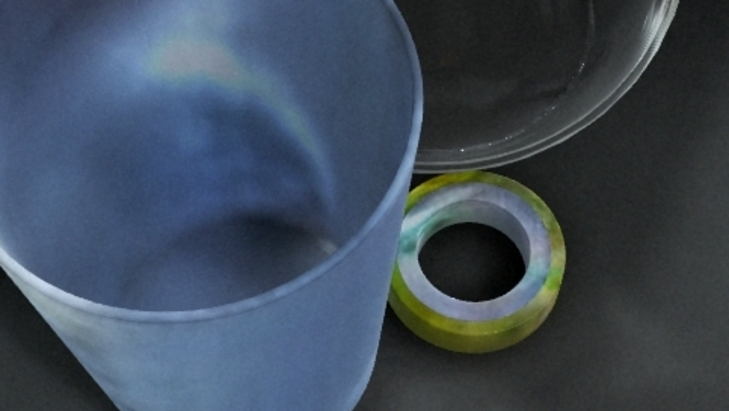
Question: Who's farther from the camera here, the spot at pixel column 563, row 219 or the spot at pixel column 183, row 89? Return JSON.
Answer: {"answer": "spot at pixel column 563, row 219"}

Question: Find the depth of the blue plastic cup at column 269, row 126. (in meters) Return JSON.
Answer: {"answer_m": 0.327}

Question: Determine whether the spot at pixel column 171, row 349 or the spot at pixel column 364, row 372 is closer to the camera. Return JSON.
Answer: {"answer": "spot at pixel column 171, row 349"}

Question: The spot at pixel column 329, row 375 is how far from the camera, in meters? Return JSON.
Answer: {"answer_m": 0.291}

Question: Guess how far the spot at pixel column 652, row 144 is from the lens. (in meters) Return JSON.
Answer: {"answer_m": 0.381}

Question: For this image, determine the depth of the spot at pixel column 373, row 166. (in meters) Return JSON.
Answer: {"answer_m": 0.303}

